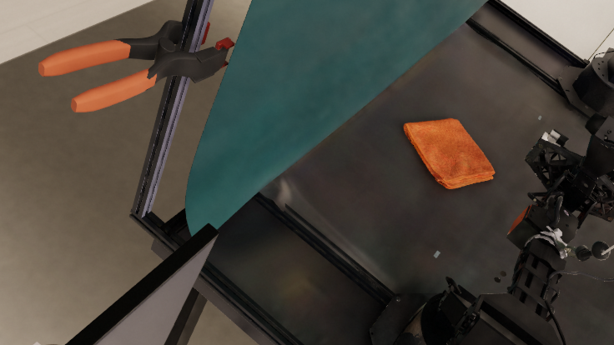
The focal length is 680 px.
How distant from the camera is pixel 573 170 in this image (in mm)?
902

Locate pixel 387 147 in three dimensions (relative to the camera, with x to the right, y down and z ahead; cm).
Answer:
(15.4, -4.7, 129.4)

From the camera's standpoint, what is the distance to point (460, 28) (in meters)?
1.657

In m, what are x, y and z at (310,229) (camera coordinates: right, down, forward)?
(0.007, 0.090, 1.087)

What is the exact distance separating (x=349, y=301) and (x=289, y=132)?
0.291 metres

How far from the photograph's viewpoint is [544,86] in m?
1.625

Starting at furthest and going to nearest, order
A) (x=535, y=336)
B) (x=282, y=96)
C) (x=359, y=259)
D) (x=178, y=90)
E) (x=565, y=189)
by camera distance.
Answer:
(x=359, y=259)
(x=282, y=96)
(x=565, y=189)
(x=178, y=90)
(x=535, y=336)

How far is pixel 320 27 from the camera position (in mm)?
948

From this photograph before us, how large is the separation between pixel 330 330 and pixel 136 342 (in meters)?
0.402

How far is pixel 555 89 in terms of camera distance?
1.630 metres

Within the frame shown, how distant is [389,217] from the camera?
118.1 cm

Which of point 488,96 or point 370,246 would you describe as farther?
point 488,96

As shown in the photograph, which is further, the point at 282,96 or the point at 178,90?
the point at 282,96

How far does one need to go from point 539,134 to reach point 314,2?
827 millimetres

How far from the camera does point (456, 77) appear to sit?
152.3 cm

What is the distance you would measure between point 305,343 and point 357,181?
0.335 meters

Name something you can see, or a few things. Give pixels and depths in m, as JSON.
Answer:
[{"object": "orange cloth", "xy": [453, 158], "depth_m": 1.316}]

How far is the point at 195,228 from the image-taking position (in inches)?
38.83
